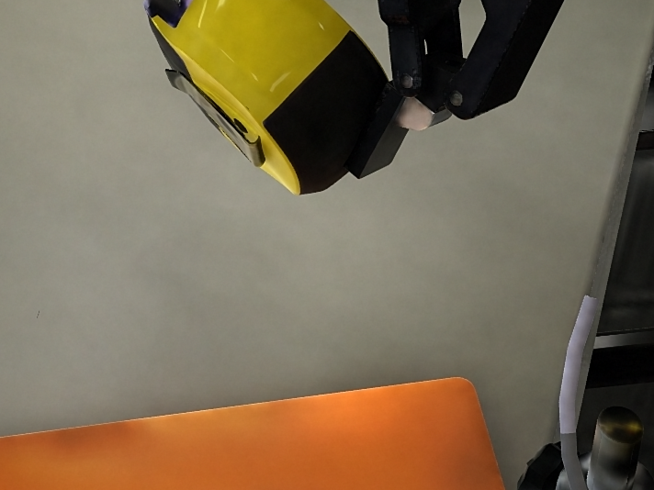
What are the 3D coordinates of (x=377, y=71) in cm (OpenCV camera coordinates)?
(1.7, -5.8, 113.1)

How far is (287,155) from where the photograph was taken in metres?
1.123

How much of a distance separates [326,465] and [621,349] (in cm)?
112.2

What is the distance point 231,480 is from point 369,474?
0.154ft

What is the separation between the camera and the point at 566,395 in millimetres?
867

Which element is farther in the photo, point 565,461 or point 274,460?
point 274,460

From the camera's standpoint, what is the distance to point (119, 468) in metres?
1.144

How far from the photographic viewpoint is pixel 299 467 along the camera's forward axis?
1149 millimetres

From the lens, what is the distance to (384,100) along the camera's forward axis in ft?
3.693

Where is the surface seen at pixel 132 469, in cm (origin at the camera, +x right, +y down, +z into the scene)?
(-6.5, 7.5, 114.4)

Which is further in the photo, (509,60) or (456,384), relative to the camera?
(456,384)

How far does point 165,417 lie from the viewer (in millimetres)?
1159

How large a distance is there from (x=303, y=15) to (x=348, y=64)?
0.88 inches

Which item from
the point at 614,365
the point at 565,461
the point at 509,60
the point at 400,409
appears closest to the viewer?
the point at 565,461

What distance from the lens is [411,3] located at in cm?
110.4

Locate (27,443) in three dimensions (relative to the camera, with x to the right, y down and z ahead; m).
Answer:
(-0.101, 0.067, 1.147)

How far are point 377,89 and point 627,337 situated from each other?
1.150m

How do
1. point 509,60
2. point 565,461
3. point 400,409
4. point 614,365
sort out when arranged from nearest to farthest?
point 565,461 < point 509,60 < point 400,409 < point 614,365

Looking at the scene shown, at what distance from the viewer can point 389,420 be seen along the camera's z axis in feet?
3.821

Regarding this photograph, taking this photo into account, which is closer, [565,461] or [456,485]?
[565,461]

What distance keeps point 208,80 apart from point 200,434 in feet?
0.402

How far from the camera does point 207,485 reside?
114.2cm

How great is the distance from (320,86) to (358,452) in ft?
0.425
